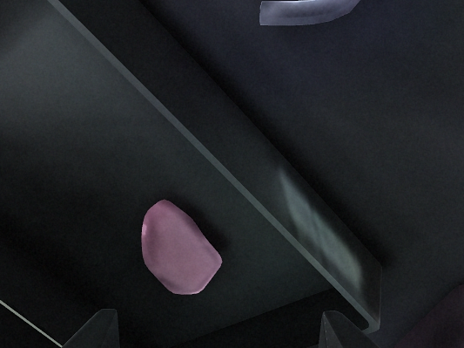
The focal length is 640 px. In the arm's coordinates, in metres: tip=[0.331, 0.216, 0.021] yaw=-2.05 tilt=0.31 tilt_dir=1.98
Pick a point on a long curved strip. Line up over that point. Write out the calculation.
Long curved strip: at (298, 8)
Going straight down, the gripper lands at: (270, 107)
Gap right in the picture ≈ 0.006 m
Gap up in the picture ≈ 0.041 m
Picture right, in the arm's axes = (cos(yaw), sin(yaw)) = (cos(-2.05), sin(-2.05)) = (-0.461, -0.887)
Picture up, in the arm's axes = (-sin(yaw), cos(yaw)) = (0.887, -0.461)
Move = gap right × picture right + gap up × picture up = 0.006 × (-0.461, -0.887) + 0.041 × (0.887, -0.461) = (0.034, -0.024) m
Goal = tip + move = (0.331, 0.216) + (0.034, -0.024) = (0.365, 0.192) m
Distance to move = √(0.034² + (-0.024)²) = 0.042 m
Lined up already (within 0.02 m)? 0.042 ≥ 0.02, so no
